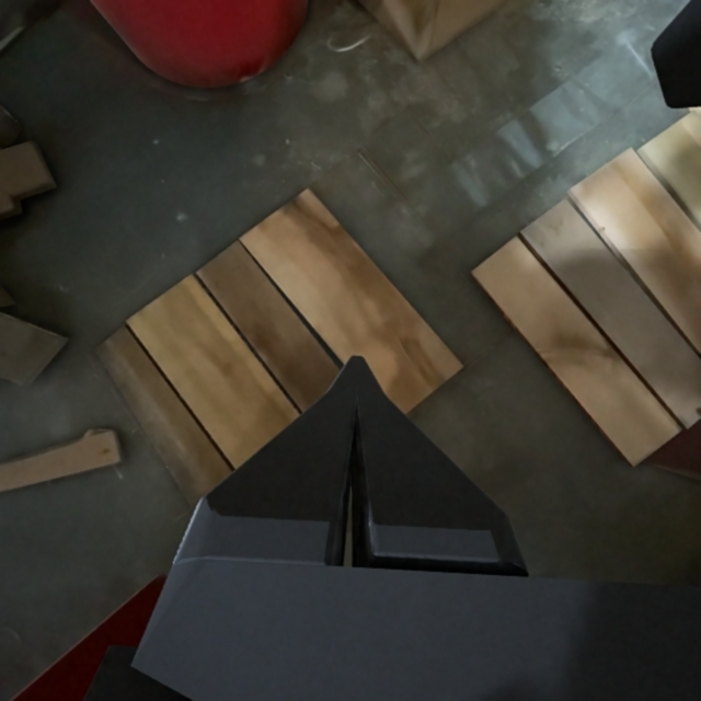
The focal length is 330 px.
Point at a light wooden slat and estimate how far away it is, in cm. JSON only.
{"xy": [549, 303], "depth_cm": 29.1}
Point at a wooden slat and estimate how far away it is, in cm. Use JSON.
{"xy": [605, 288], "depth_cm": 29.1}
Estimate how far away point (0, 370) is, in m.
0.273
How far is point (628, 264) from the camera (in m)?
0.294
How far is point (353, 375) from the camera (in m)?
0.093
